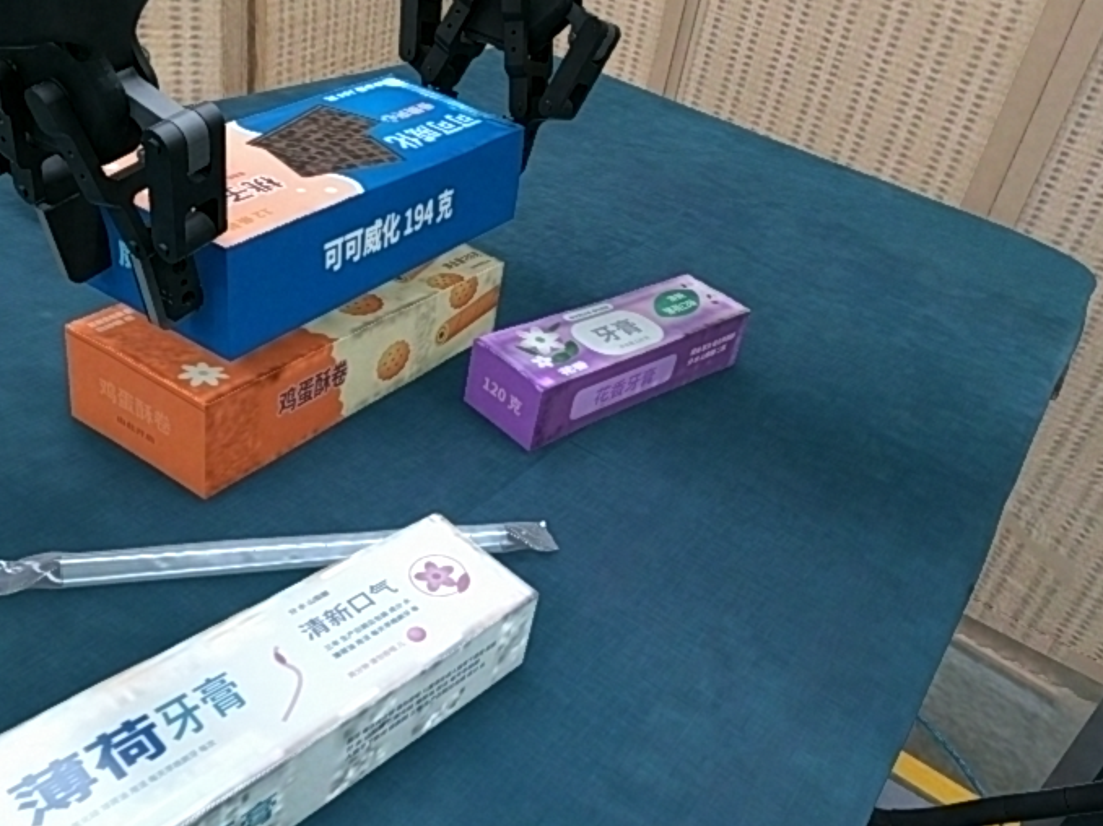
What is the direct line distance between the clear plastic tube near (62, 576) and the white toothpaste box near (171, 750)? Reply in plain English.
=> 12.2 centimetres
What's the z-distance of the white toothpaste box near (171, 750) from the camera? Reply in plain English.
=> The depth is 30.8 centimetres.
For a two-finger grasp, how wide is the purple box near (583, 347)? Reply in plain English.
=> The purple box near (583, 347): about 6.6 centimetres.
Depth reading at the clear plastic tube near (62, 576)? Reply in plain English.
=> I'd estimate 39.4 centimetres.
